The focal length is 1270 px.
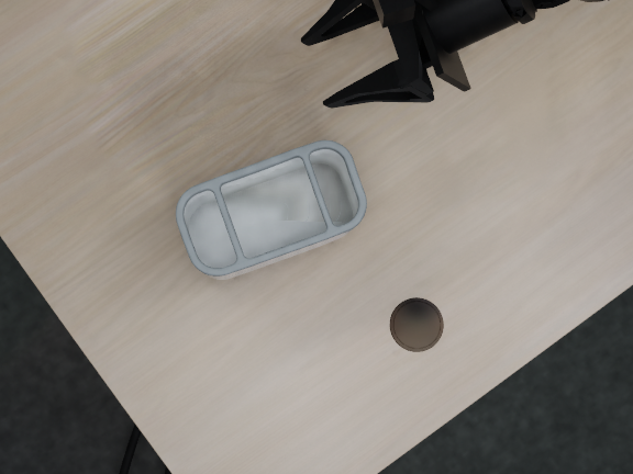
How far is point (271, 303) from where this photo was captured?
1.129 m

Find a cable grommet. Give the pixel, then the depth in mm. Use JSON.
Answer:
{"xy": [417, 314], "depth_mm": 1133}

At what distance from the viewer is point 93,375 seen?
173.9 centimetres

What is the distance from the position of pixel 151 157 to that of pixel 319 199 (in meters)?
0.190

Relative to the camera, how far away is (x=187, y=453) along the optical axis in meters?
1.115

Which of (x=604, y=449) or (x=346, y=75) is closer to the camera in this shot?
(x=346, y=75)

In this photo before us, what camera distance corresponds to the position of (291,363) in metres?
1.126

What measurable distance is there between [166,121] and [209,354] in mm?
213

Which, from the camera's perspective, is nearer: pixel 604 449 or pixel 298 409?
pixel 298 409

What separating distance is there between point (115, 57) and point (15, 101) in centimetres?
9.7

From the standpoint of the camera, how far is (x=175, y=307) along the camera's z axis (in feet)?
3.690

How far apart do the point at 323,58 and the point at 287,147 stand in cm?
8.8

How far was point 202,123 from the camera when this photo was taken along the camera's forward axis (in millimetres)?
1140

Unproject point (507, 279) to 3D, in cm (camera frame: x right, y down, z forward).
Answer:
(17.2, 3.8, 114.1)

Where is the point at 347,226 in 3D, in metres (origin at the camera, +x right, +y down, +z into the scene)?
(0.025, -0.008, 1.025)

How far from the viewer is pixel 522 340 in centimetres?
113.7

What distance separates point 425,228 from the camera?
1142 millimetres

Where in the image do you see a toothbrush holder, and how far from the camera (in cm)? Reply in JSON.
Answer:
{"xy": [243, 209], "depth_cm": 112.6}
